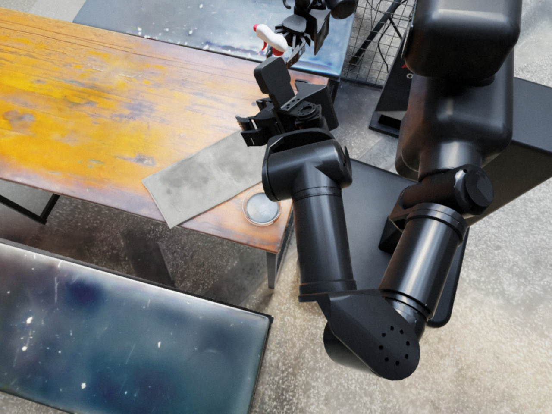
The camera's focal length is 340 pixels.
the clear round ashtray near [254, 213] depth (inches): 36.8
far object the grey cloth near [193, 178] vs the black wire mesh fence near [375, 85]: black wire mesh fence
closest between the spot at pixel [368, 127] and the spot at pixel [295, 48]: spot at pixel [295, 48]
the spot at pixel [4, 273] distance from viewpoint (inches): 43.6
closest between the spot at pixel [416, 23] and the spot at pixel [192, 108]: spot at pixel [416, 23]
